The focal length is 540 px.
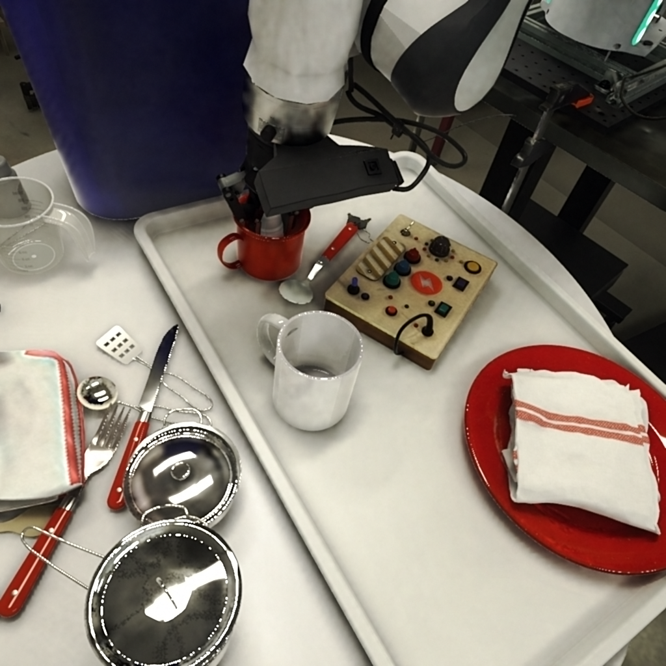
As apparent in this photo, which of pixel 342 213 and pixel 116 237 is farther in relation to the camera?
pixel 342 213

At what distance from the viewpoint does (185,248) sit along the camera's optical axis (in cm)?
68.8

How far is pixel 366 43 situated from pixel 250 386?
343 millimetres

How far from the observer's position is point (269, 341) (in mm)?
579

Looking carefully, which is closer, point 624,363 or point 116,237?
point 624,363

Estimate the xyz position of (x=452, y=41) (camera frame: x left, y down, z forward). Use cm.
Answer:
(-8.8, -21.6, 40.0)

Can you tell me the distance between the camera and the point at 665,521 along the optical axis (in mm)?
525

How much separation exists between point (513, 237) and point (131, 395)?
0.571 m

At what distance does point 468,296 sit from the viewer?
2.166 ft

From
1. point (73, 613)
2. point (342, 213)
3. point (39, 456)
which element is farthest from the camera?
point (342, 213)

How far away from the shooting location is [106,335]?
23.14 inches

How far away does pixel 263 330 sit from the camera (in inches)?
22.09

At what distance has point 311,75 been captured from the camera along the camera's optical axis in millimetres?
443

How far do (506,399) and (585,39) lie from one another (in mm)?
549

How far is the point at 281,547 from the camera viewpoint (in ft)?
1.581

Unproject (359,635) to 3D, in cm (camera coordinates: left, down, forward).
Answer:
(-2.1, 23.6, 42.1)

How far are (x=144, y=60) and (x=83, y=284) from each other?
10.14 inches

